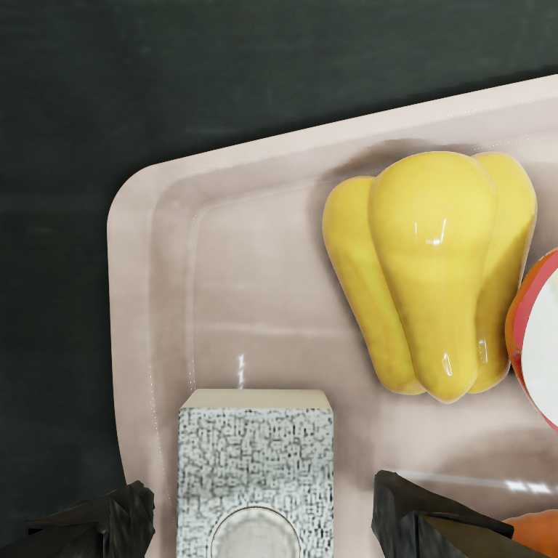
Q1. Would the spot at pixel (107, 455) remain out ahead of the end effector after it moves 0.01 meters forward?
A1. Yes.

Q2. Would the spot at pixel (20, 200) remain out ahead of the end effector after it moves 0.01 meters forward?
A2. Yes.

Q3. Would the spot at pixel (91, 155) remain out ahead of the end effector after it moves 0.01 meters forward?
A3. Yes.

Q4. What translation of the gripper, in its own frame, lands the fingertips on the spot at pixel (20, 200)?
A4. Left by 0.079 meters, then up by 0.082 meters, then forward by 0.026 meters.

